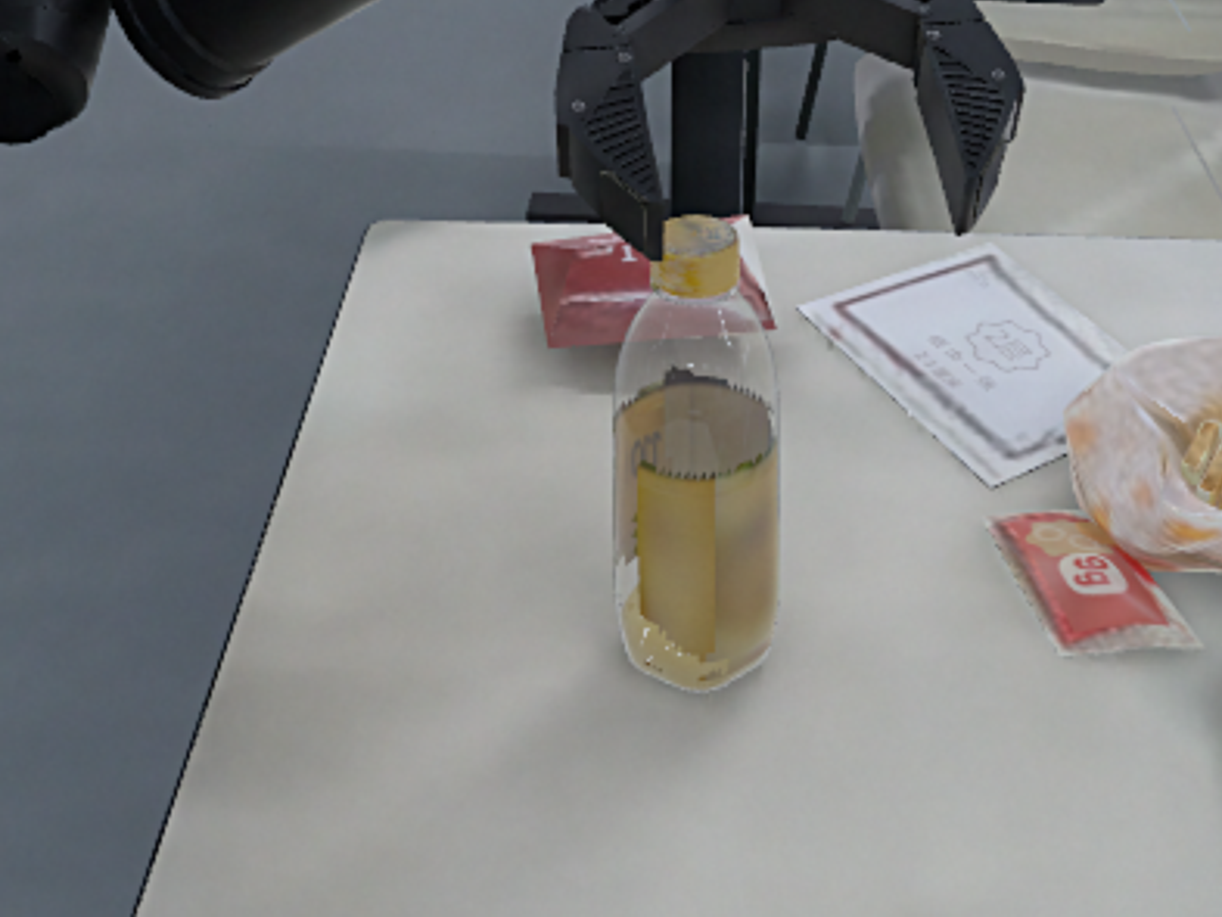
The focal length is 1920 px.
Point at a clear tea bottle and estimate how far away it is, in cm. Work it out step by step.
Pixel: (704, 464)
Opposite edges: (612, 484), (779, 484)
Size in the image = 779 - 612 = 167 px
Real size ≈ 6.1 cm
Depth = focal length · real size / size in the image = 1920 · 6.1 / 167 = 70.1 cm
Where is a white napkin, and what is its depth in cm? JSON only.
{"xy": [1027, 359], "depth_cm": 93.8}
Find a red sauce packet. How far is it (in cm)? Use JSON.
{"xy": [1074, 564], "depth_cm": 78.9}
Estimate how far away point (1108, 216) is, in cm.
171.3
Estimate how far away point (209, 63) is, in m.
0.835
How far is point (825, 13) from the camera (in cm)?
68.3
